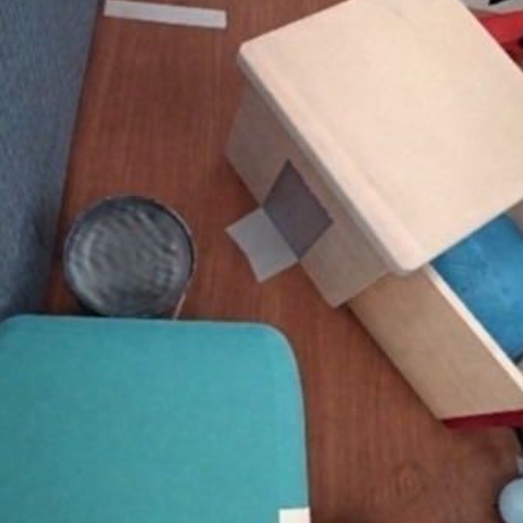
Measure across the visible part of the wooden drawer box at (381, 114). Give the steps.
True size: about 14.8 cm
Edges: (315, 14), (464, 237)
Size in pixels = sqrt((464 - 315)^2 + (237 - 14)^2) = 268 px
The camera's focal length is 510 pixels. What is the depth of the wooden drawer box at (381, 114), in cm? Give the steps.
Distance from the camera = focal length * true size / size in pixels = 510 * 14.8 / 268 = 28.2 cm
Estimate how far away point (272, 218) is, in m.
0.35
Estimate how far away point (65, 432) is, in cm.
15.0
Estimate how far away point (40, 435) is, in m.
0.15
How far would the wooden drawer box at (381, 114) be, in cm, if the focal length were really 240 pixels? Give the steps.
Distance from the camera = focal length * true size / size in pixels = 240 * 14.8 / 268 = 13.3 cm
